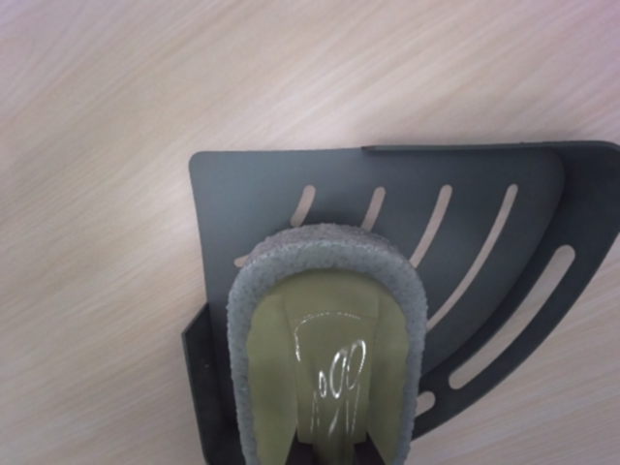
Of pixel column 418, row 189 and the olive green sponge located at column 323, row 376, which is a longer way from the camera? Pixel column 418, row 189
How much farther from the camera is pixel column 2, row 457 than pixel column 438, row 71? Roughly 8.9 centimetres
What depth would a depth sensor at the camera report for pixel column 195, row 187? Roughly 15.5 centimetres
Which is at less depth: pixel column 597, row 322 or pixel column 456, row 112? Pixel column 456, row 112
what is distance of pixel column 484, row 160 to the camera Roughly 15.0 centimetres
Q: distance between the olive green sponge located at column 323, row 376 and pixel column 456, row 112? Roughly 15.0 centimetres
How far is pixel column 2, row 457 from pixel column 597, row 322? Roughly 49.3 centimetres
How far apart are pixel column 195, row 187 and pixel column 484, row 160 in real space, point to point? Roughly 17.0 centimetres
